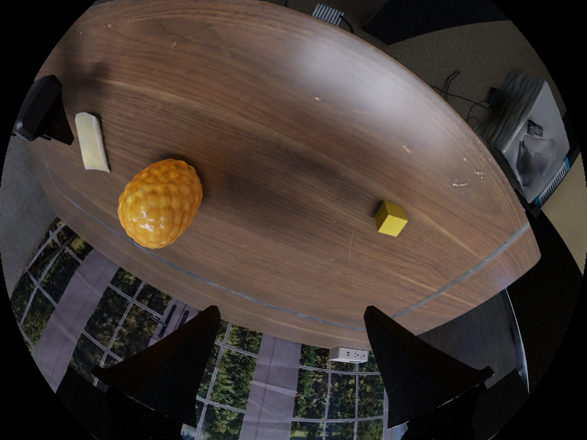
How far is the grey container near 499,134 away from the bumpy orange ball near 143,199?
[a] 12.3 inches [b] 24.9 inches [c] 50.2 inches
[c]
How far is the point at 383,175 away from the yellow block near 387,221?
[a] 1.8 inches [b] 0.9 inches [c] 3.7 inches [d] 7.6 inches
[a]
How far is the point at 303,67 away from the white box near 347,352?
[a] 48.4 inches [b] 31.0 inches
[b]
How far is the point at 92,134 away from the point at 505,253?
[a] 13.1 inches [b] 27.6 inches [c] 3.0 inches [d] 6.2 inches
[b]
